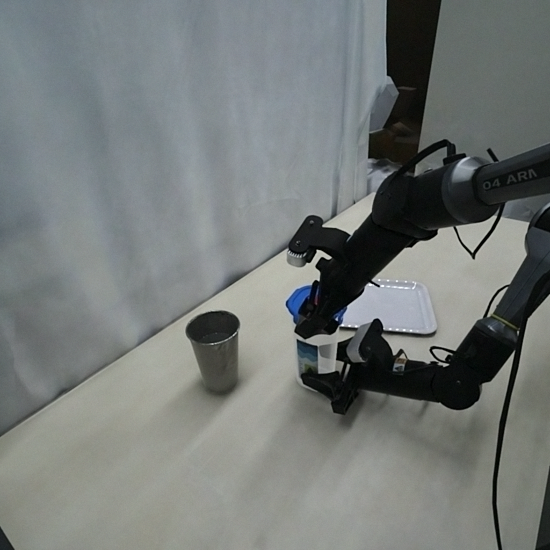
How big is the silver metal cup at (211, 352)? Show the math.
Real size ~ 13.9 cm
Endpoints: (210, 390), (213, 309)
Apparent size = sqrt((213 - 210)**2 + (390 - 309)**2) = 81 px
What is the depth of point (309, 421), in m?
0.599
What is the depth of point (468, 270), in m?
0.963
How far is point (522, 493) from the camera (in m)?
0.494
